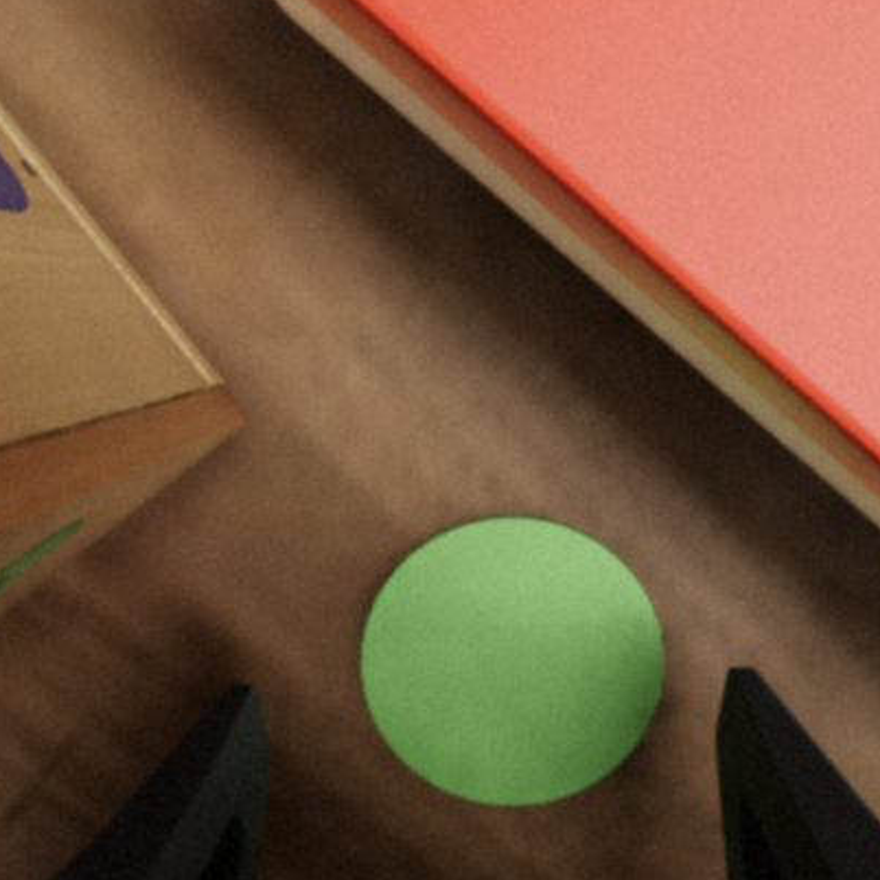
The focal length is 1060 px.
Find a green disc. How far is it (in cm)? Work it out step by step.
Pixel: (495, 686)
Edge pixels: (359, 660), (662, 660)
Apparent size = 662 − 359 = 303 px
Real size ≈ 4.3 cm
Distance from the camera = focal length × real size ÷ apparent size = 1060 × 4.3 ÷ 303 = 15.0 cm
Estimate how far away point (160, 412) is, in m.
0.117
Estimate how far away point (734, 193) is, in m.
0.063
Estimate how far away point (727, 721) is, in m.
0.126
